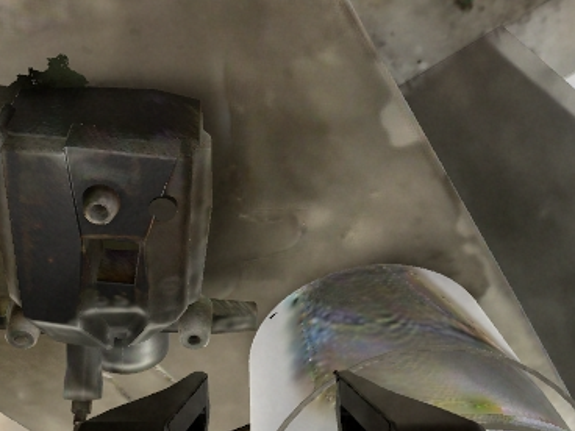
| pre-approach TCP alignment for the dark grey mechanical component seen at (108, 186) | Left 6.6cm / up 5.2cm |
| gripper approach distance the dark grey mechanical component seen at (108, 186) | 7.0cm |
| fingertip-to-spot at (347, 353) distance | 11.4cm |
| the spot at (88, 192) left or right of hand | Left |
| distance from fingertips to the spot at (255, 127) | 15.4cm |
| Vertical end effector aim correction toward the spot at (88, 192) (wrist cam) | Up |
